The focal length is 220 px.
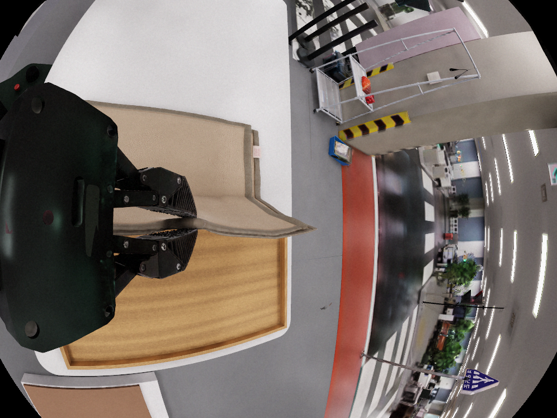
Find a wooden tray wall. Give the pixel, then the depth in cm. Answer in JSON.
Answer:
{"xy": [179, 355], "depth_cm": 31.0}

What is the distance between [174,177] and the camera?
139 mm

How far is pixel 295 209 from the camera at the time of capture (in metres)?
1.68

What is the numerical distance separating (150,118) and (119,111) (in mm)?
61

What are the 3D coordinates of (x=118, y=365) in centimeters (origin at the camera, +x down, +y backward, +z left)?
(26.7, -22.9, 27.3)

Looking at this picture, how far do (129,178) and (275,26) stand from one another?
760mm

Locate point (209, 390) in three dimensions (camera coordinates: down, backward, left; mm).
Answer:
(1233, -1058, 463)

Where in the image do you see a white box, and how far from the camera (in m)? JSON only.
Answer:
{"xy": [159, 417], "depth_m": 0.718}

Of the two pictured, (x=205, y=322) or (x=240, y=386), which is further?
(x=240, y=386)

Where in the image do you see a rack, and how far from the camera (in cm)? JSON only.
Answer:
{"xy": [330, 106], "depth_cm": 180.1}

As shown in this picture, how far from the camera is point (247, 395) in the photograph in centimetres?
123.5

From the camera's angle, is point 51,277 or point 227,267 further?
point 227,267

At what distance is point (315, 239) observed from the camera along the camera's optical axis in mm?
1812

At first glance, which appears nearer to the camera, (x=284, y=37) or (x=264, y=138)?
(x=264, y=138)

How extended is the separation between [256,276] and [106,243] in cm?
41.4

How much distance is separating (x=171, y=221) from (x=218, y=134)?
28.2cm

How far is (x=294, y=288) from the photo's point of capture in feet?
5.32

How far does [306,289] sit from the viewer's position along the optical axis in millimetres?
1708

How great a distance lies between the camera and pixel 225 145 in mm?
419

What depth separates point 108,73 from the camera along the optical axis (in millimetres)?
261
